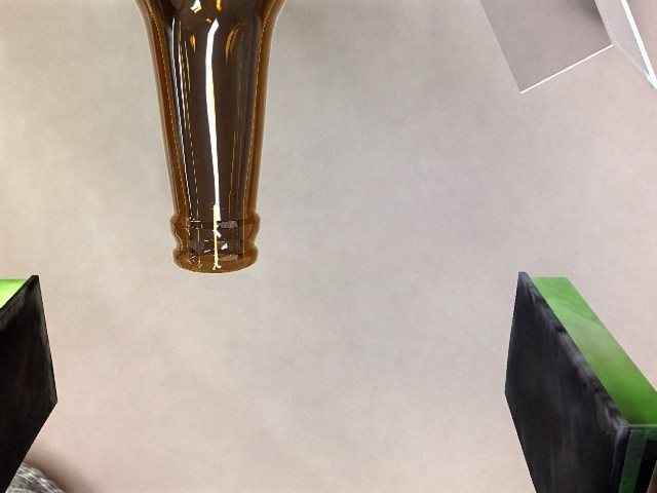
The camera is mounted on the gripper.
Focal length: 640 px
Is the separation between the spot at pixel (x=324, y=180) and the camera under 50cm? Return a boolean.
true
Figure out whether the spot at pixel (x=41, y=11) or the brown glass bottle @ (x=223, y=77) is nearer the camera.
the brown glass bottle @ (x=223, y=77)
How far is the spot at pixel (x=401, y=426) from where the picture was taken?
24.7cm
